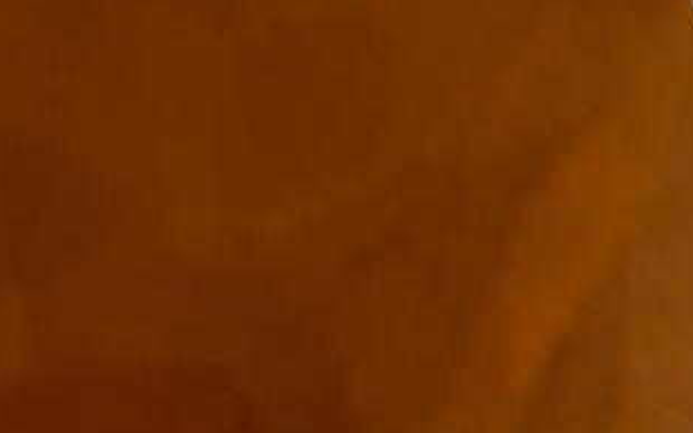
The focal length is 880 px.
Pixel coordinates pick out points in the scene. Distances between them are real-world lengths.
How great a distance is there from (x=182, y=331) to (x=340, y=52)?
0.04 metres

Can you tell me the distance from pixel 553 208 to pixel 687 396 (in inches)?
3.35

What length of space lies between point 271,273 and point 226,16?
1.17 inches

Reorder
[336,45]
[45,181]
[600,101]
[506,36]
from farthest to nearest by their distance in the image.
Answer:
[600,101] → [506,36] → [336,45] → [45,181]

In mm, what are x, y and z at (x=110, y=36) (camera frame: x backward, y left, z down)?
(-87, 22, -17)

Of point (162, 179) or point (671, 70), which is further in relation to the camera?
point (671, 70)

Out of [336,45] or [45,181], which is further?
[336,45]

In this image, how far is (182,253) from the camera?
0.10 meters

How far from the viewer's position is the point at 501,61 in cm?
13.3

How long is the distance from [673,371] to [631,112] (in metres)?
0.07

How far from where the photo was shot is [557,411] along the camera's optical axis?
0.16 m

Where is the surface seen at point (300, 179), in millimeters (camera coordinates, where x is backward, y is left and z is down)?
(-107, 5, -4)

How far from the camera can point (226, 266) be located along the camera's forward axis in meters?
0.10

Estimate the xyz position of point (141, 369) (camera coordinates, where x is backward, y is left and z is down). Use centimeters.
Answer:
(-9.4, 2.2, 1.6)

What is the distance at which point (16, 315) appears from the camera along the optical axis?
84mm

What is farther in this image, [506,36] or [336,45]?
[506,36]

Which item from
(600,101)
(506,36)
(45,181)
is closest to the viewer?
(45,181)

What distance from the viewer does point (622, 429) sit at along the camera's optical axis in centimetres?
18.1

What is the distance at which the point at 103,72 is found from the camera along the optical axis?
8.7 cm

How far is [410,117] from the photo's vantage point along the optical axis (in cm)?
11.9

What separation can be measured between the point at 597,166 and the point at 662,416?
72 millimetres

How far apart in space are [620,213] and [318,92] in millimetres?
83

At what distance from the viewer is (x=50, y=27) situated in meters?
0.08
